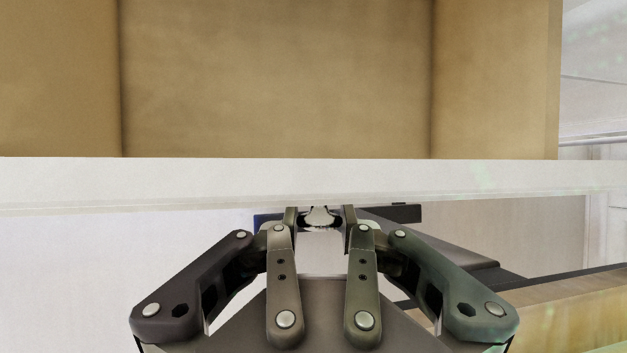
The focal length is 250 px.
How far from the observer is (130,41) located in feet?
0.587

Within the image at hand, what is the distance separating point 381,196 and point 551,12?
15.8 cm

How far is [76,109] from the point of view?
0.133m

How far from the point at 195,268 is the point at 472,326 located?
105 millimetres

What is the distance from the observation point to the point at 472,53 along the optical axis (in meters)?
0.195

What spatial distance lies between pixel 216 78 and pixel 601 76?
0.385 meters

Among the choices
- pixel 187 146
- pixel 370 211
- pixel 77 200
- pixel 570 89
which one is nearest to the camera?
pixel 77 200

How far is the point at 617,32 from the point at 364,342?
277mm

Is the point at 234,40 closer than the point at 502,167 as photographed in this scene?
No

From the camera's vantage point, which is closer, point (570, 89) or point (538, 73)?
point (538, 73)

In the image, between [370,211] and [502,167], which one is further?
[370,211]

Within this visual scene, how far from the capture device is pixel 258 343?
0.079m

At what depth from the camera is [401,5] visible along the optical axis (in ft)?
0.750

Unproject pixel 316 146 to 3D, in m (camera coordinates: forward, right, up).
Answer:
(0.214, 0.003, 0.025)

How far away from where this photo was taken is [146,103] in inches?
7.19

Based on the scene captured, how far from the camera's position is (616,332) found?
265 millimetres

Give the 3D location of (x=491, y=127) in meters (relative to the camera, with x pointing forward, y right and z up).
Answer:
(0.180, 0.128, 0.035)

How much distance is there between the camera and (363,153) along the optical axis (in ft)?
0.737

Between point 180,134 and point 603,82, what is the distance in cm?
48.4

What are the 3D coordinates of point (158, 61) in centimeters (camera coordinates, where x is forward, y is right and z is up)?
(18.4, -11.3, 8.4)

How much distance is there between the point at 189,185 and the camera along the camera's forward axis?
0.083 meters

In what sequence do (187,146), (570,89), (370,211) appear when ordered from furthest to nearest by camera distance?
(370,211)
(570,89)
(187,146)

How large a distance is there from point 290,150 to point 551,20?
183 millimetres
